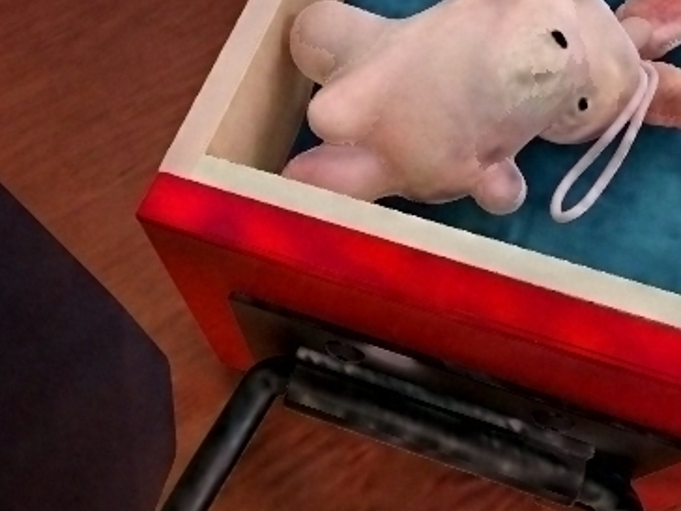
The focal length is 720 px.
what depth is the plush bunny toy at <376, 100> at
Estimated at 0.134 metres.
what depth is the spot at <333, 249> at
Estimated at 0.114 metres.
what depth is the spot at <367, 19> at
Estimated at 0.141 metres.
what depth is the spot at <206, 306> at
Estimated at 0.149 metres.
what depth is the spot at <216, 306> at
Estimated at 0.146 metres.
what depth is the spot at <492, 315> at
Estimated at 0.108 metres.
